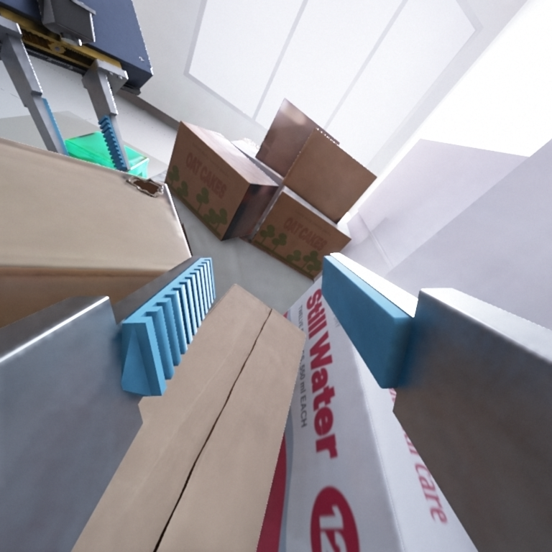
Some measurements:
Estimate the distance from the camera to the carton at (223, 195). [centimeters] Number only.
49.7
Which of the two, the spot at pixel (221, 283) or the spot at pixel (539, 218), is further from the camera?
spot at pixel (221, 283)
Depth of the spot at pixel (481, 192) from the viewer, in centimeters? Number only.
32.2
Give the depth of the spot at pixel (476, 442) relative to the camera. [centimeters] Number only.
2.6
